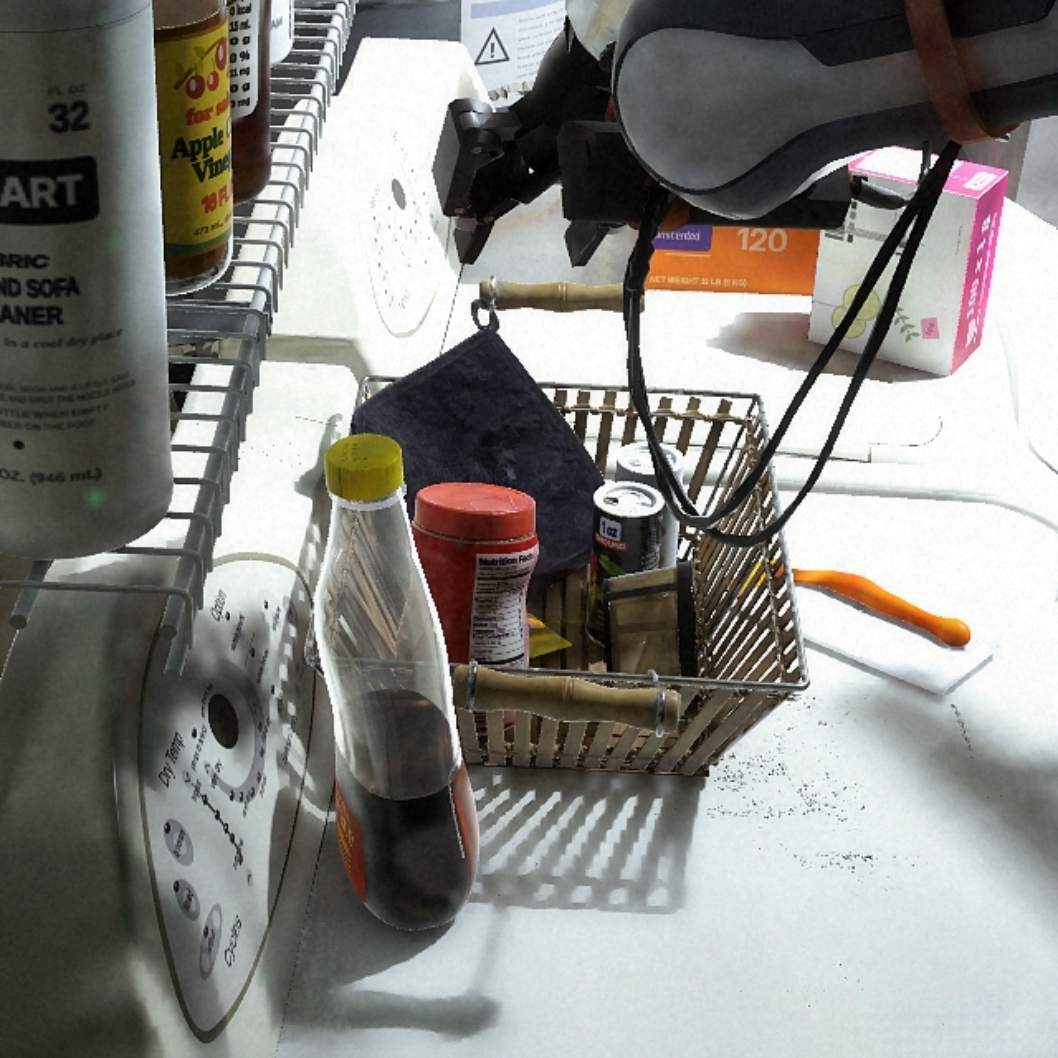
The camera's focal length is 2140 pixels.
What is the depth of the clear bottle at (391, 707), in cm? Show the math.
Physical size ≈ 5.9 cm
Endpoints: (334, 715), (450, 700)
Apparent size = √((450 − 334)² + (715 − 700)²) = 117 px
Distance from the camera = focal length × physical size ÷ apparent size = 2140 × 5.9 ÷ 117 = 107.9 cm
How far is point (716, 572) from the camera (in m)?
1.30
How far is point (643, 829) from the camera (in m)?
1.13
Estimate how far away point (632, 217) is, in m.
0.92
